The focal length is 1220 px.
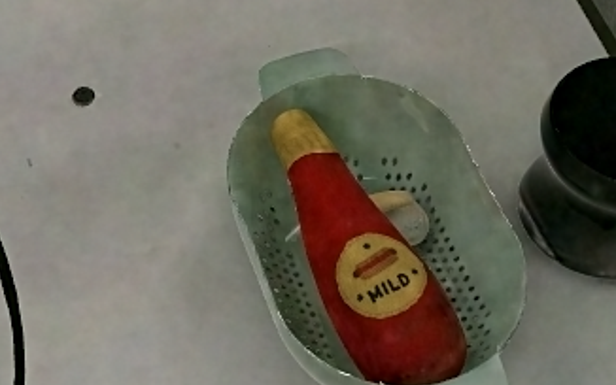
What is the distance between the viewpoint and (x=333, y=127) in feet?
3.170

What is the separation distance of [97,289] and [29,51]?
25.3 centimetres

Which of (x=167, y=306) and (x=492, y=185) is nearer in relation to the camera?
(x=167, y=306)

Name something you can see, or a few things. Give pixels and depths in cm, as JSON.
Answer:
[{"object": "big black cup", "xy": [598, 206], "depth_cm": 88.5}, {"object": "red ketchup bottle", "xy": [393, 287], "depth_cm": 82.1}]

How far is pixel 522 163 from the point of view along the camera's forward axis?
3.315 ft

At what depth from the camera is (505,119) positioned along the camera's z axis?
1035mm

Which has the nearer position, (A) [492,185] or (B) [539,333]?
(B) [539,333]

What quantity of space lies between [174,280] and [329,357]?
5.31 inches

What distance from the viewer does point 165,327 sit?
3.033ft

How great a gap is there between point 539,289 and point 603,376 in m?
0.081

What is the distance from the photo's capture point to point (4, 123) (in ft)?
3.372

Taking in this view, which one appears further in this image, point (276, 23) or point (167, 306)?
point (276, 23)

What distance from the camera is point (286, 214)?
96.8 centimetres

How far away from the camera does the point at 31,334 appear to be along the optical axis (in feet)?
3.017

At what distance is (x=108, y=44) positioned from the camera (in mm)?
1077

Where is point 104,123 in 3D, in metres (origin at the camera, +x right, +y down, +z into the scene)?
(-0.172, -0.058, 1.029)

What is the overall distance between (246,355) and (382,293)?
0.143m

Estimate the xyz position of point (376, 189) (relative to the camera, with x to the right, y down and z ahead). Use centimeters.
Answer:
(5.5, -0.2, 98.3)
